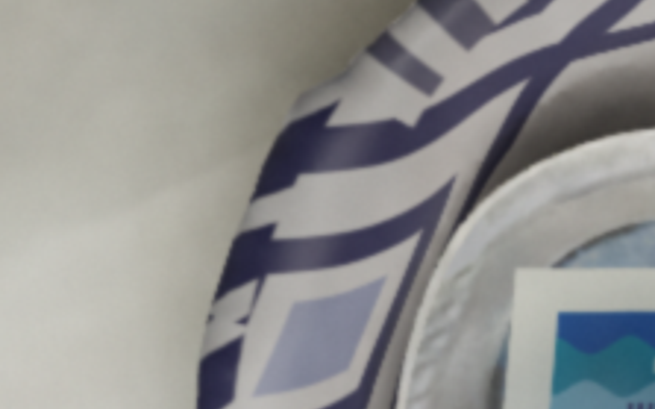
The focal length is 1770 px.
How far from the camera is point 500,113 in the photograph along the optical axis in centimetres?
21.9

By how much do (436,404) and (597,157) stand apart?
3.7 cm

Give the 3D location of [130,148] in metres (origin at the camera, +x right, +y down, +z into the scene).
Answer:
(-0.026, -0.007, 0.234)

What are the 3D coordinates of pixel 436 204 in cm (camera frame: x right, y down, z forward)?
(1.3, 0.0, 21.4)

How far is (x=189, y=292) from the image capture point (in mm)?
239

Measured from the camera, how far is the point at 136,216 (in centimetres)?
23.6

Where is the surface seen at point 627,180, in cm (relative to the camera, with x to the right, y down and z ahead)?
(3.8, -0.3, 22.4)

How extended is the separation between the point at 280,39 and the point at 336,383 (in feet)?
0.158

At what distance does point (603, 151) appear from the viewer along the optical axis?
0.225 m

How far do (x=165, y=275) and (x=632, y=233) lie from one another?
0.062m

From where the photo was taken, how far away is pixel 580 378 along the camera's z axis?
0.203m

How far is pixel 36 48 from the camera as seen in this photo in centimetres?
23.3

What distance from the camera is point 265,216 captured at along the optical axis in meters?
0.201

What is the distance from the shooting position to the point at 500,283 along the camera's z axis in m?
0.228

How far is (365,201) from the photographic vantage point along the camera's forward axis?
0.665 feet
